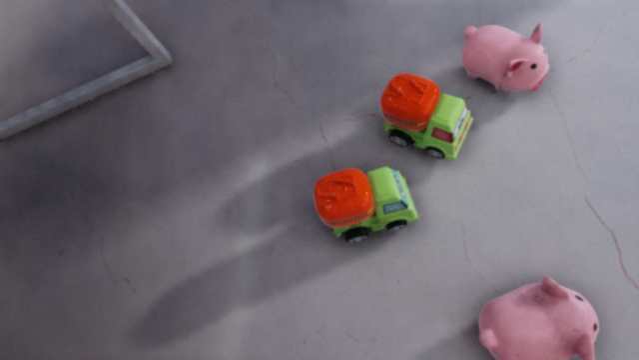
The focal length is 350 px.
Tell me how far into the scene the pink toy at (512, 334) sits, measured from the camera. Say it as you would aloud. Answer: Fourteen centimetres
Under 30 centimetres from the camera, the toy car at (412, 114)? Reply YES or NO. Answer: YES
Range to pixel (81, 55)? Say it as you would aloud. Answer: Thirty-three centimetres
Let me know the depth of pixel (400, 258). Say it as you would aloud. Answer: Nineteen centimetres
